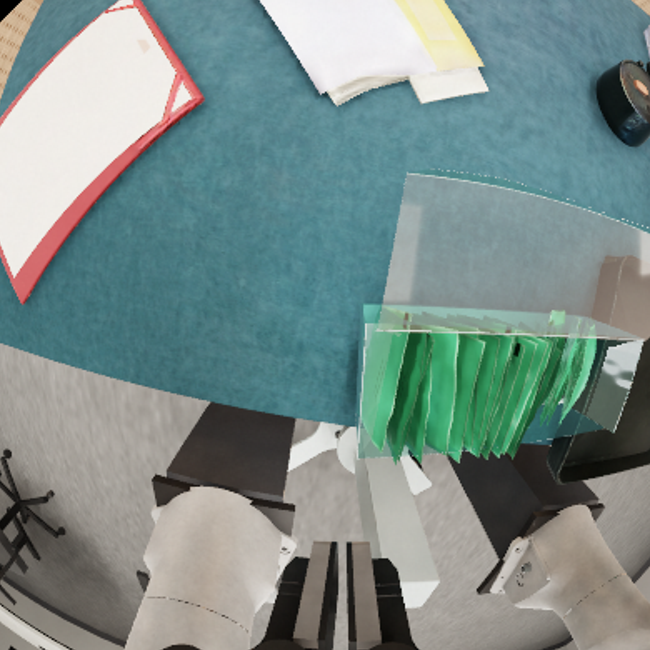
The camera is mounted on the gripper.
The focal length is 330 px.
what depth is the black cylinder at (620, 85) at
A. 16.8 cm
B. 8.0 cm
Answer:
A
the depth at the green sachet at (394, 355)?
A. 20.9 cm
B. 41.8 cm
Answer:
A
Compute the depth of the clear box at (499, 245) in camera coordinates.
A. 27.4 cm
B. 13.6 cm
Answer:
B
Which one is less deep in the scene, the spot at pixel (295, 525) or the folder at (52, 175)?
A. the folder at (52, 175)
B. the spot at pixel (295, 525)
Answer:
A
Could you estimate how far the spot at pixel (327, 42) is from the camera?
A. 40.4 cm
B. 21.1 cm
C. 77.2 cm
Answer:
B
Which has the larger distance to the camera, the spot at pixel (552, 460) or the spot at pixel (222, 125)?
A. the spot at pixel (222, 125)
B. the spot at pixel (552, 460)
Answer:
B
Which object has the greater depth, the spot at pixel (439, 492) or the spot at pixel (240, 85)?
A. the spot at pixel (439, 492)
B. the spot at pixel (240, 85)
Answer:
A
Along the viewing direction, how far away is the spot at pixel (357, 124)?
A. 11.8 cm
B. 23.9 cm
C. 48.3 cm
Answer:
B
